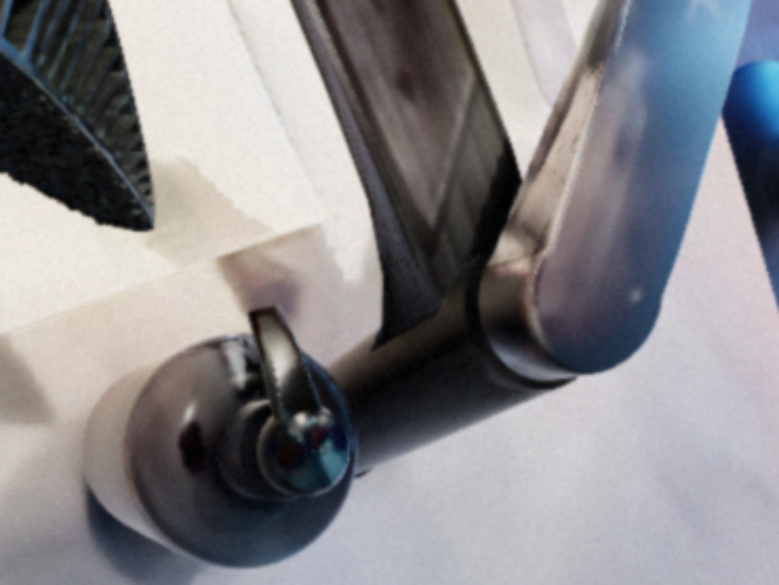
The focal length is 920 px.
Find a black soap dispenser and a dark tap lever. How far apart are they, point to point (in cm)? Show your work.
Black soap dispenser: at (175, 474), depth ≈ 24.1 cm
Dark tap lever: at (649, 15), depth ≈ 21.9 cm
Offset across the image ≈ 16.3 cm
Depth offset = 24.1 - 21.9 = 2.2 cm
Distance = √(offset across the image² + depth offset²) = √(16.3² + 2.2²) = 16.4 cm
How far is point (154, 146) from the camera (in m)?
0.417
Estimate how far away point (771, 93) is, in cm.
176.7
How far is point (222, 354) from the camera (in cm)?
25.0
